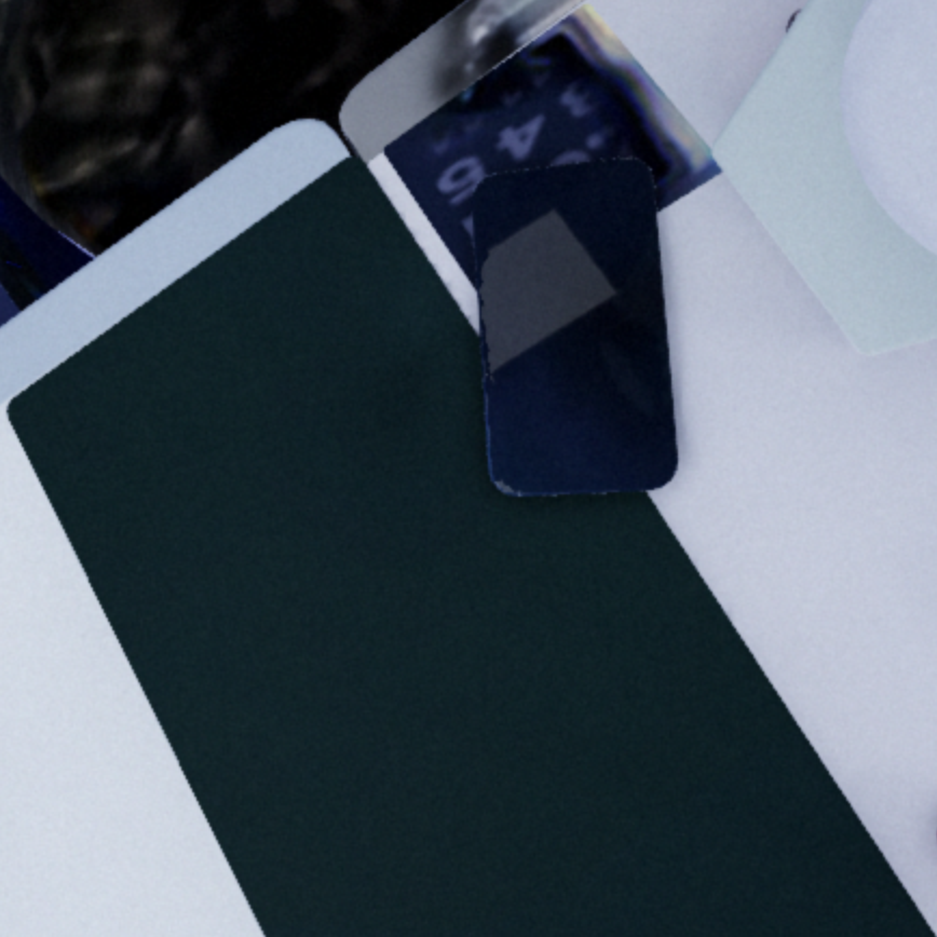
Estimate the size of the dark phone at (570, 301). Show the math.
Real span ~ 15.5 cm
Edge pixels: (560, 164), (585, 494)
Apparent span = sqrt((585 - 560)**2 + (494 - 164)**2) = 331 px
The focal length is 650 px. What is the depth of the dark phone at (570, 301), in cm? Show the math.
Depth = focal length * real span / apparent span = 650 * 15.5 / 331 = 30.4 cm
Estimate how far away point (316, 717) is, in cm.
31.8
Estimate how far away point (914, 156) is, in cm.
13.6
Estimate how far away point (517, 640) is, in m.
0.302
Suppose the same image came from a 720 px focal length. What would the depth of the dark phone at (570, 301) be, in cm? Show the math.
Depth = focal length * real span / apparent span = 720 * 15.5 / 331 = 33.7 cm
